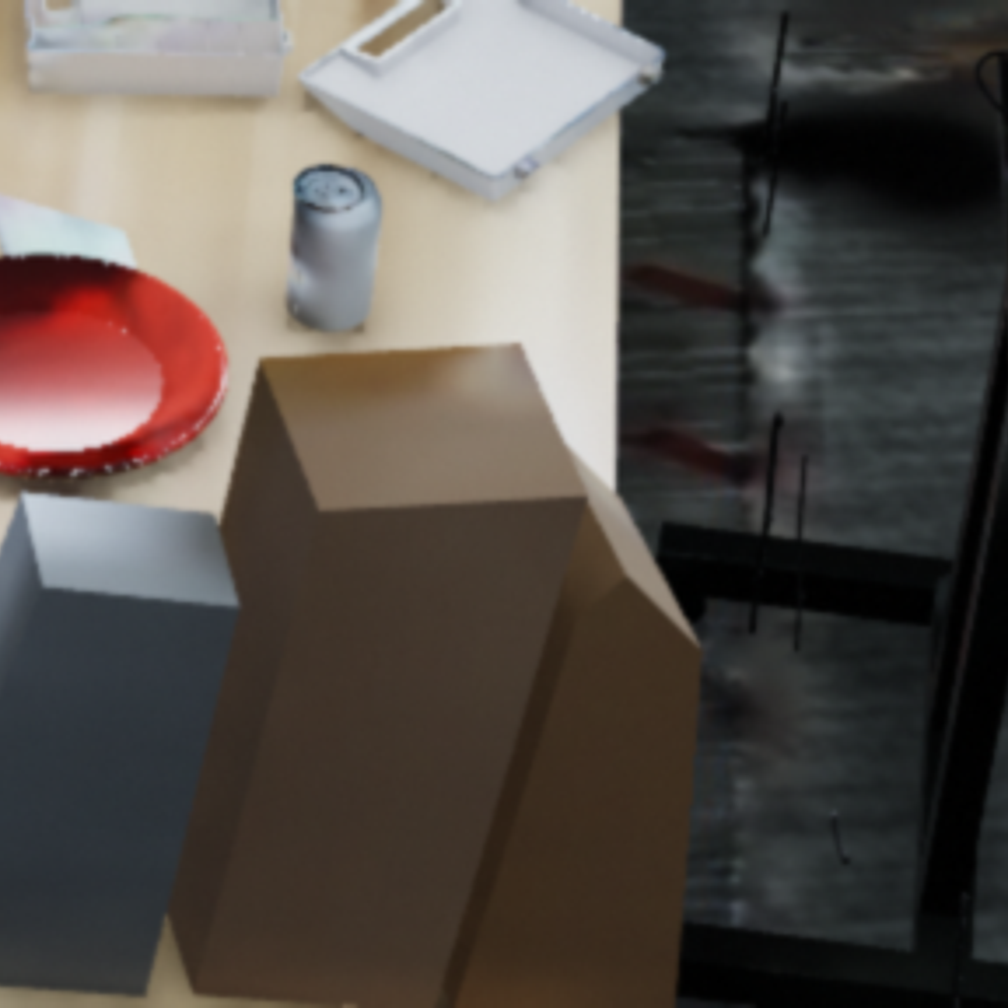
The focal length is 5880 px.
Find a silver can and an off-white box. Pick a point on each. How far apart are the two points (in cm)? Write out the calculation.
Silver can: at (334, 278), depth ≈ 435.3 cm
Off-white box: at (120, 68), depth ≈ 458.3 cm
Gap in the image plane ≈ 24.4 cm
Depth gap = 458.3 - 435.3 = 23.0 cm
Straight-line distance = √(gap in the image plane² + depth gap²) = √(24.4² + 23.0²) = 33.5 cm
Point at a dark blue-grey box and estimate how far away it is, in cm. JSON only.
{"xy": [89, 670], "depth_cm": 366.6}
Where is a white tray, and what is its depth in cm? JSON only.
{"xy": [533, 85], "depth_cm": 465.7}
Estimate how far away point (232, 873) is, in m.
3.783
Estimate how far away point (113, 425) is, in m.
4.285
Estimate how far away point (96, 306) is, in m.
4.383
